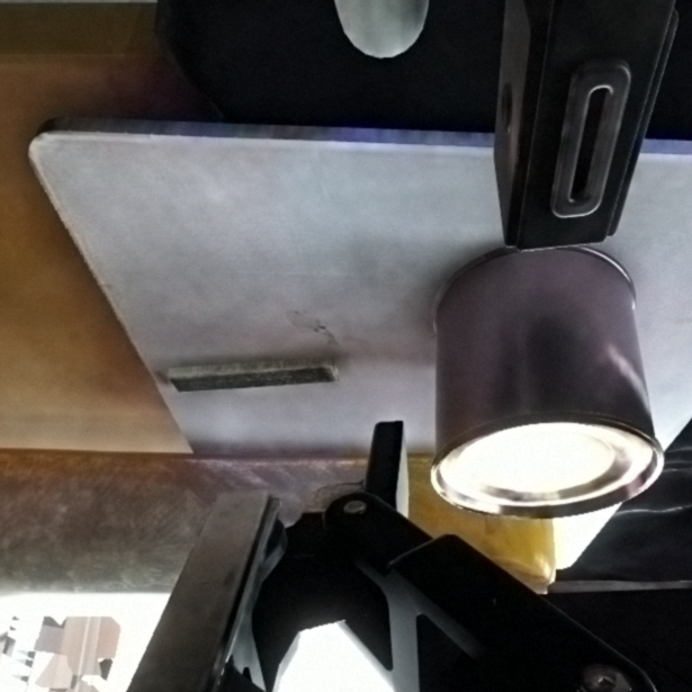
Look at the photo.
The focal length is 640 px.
Relative to the camera, is pixel x=332, y=400 farther off than pixel x=180, y=33? (Y/N)
Y
Relative to the camera, is the dark bar at x=321, y=370 farther off than pixel x=296, y=29? (Y/N)
Y
Relative to the camera, is pixel x=495, y=582 farther off than the small tin at x=512, y=429? (Y/N)
N
